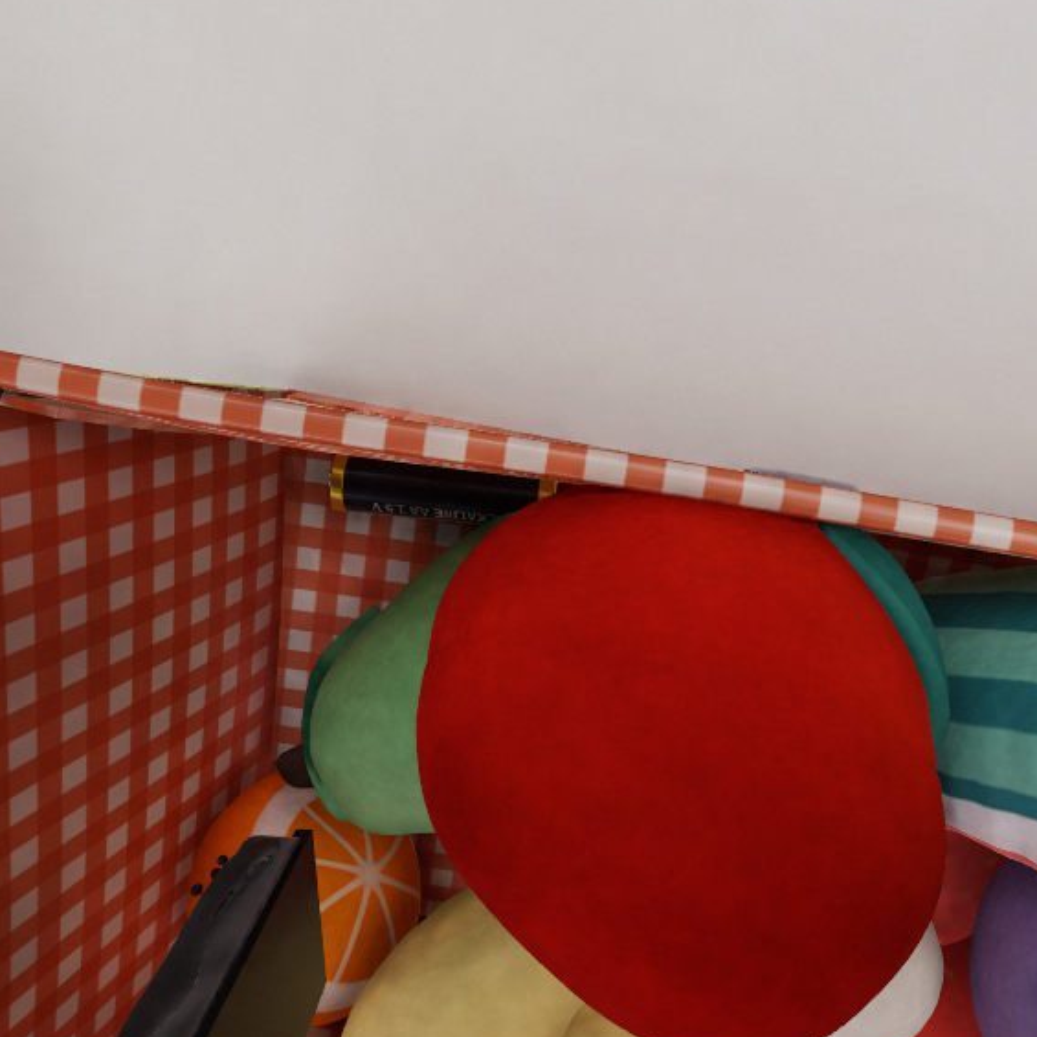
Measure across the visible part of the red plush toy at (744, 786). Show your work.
Physical size ~ 6.5 cm
Endpoints: (416, 732), (944, 820)
Size in the image = sqrt((944 - 416)**2 + (820 - 732)**2) = 535 px
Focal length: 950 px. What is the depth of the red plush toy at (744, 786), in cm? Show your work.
Distance from the camera = focal length * physical size / size in the image = 950 * 6.5 / 535 = 11.5 cm
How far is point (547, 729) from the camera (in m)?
0.108
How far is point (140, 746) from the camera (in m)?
0.190
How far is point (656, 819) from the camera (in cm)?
10.3
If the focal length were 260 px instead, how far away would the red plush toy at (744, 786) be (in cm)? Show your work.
Distance from the camera = focal length * physical size / size in the image = 260 * 6.5 / 535 = 3.2 cm
